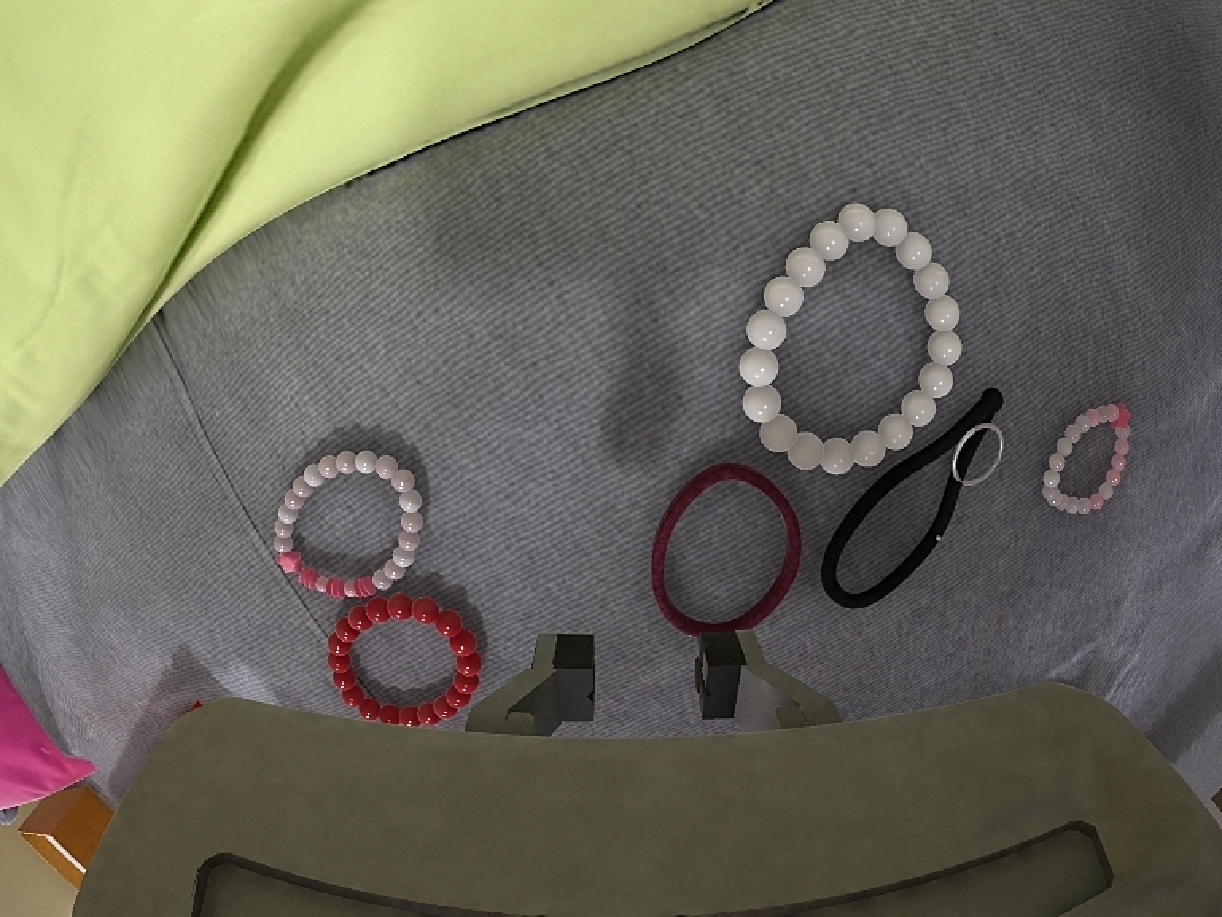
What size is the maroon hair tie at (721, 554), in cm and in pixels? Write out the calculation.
True size ≈ 5.4 cm
Opposite edges: (662, 614), (782, 494)
Size in pixels = √((782 - 662)² + (614 - 494)²) = 170 px
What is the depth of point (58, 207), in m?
0.093
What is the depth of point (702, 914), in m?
0.057
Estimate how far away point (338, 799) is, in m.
0.072
